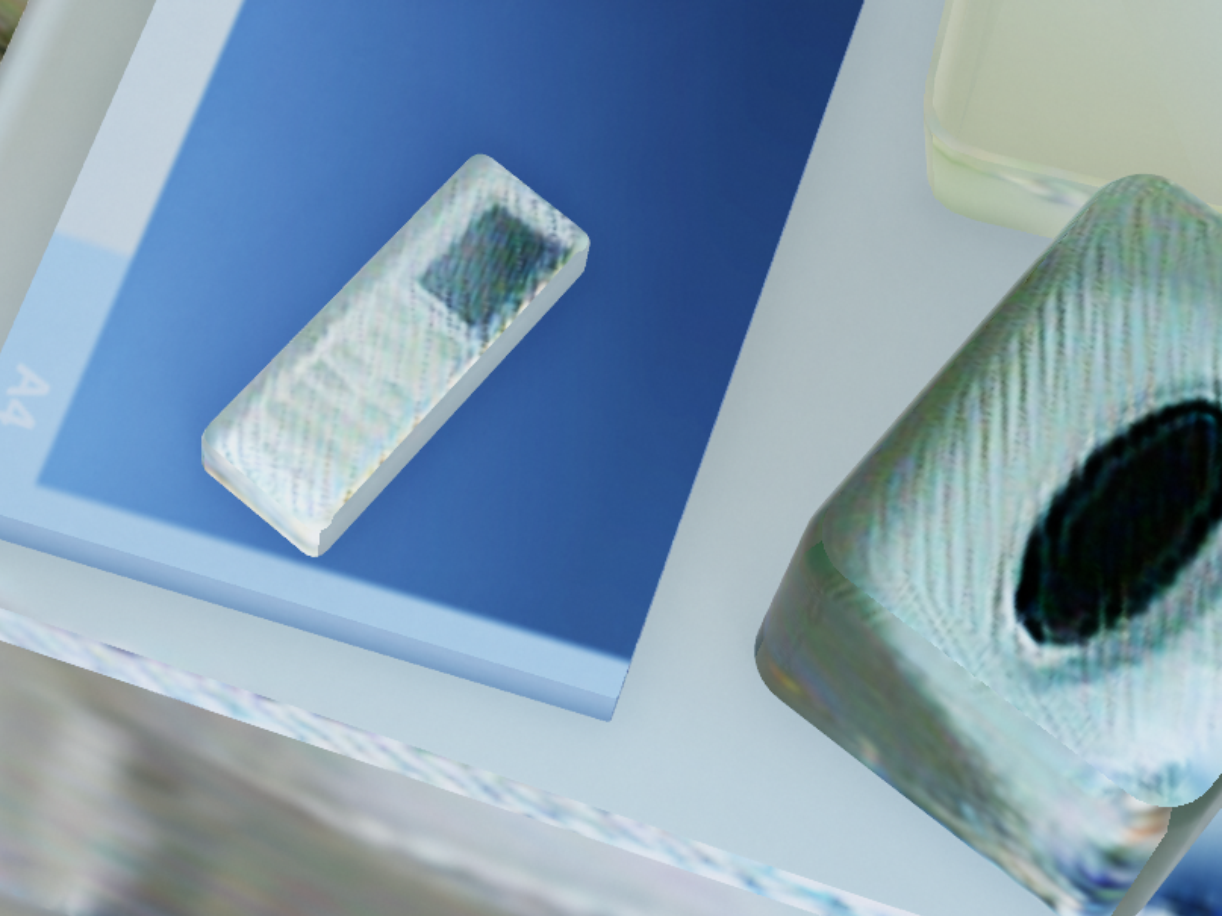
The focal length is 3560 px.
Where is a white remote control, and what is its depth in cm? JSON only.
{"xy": [402, 353], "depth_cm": 95.9}
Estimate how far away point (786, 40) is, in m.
1.026
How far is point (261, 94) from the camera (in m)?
1.009
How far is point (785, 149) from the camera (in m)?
1.011
